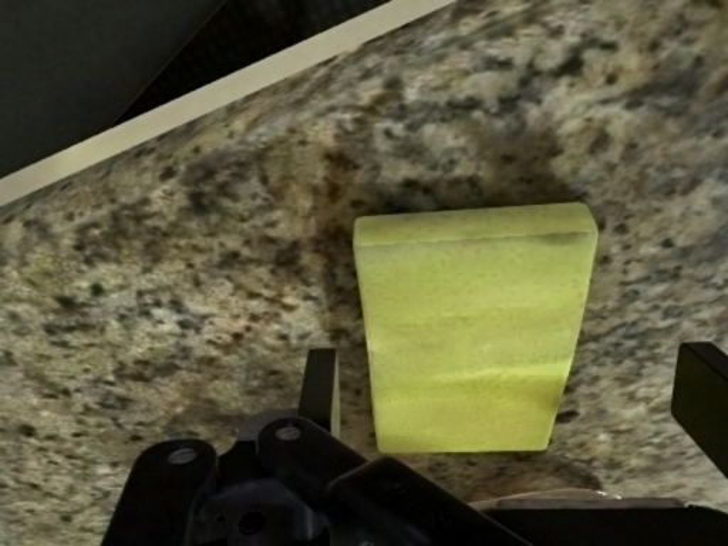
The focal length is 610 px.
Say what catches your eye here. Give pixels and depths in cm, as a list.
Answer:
- yellow green sponge (486, 322): 18.6 cm

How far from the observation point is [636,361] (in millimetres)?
230

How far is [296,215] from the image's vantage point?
0.18m

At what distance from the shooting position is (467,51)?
150 mm

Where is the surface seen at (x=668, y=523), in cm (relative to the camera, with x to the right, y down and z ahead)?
(4.5, 3.7, 9.1)

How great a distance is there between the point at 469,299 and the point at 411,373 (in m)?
0.04

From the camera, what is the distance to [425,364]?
201mm

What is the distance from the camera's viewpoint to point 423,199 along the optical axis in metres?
0.17

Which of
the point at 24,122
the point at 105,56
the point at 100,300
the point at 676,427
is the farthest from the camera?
the point at 24,122

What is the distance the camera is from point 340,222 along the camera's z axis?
181 mm

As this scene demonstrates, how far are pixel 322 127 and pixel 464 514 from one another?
4.26 inches

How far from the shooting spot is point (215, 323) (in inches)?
8.46

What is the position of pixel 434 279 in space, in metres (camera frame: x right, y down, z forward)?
(0.020, 0.002, 0.175)

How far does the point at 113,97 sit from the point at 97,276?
446 mm

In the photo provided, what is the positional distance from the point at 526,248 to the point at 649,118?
0.145 feet

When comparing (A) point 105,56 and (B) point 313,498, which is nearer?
(B) point 313,498

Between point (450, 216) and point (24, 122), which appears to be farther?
point (24, 122)

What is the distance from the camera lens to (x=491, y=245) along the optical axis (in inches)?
6.60
